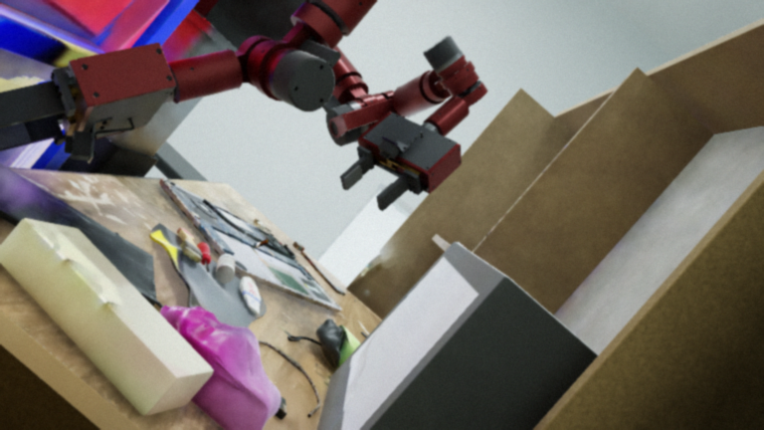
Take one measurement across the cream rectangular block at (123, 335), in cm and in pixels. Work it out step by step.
True span ≈ 18.0 cm
Edge pixels: (17, 225), (187, 402)
Apparent span = √((187 - 17)² + (402 - 225)²) = 245 px
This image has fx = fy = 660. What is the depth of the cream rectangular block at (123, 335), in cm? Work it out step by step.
Depth = focal length × true span / apparent span = 660 × 18.0 / 245 = 48.5 cm
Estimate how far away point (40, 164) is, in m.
0.784
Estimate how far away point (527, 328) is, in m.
0.485
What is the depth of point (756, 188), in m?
0.436
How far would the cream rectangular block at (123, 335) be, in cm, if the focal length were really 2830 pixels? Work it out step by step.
Depth = focal length × true span / apparent span = 2830 × 18.0 / 245 = 207.9 cm
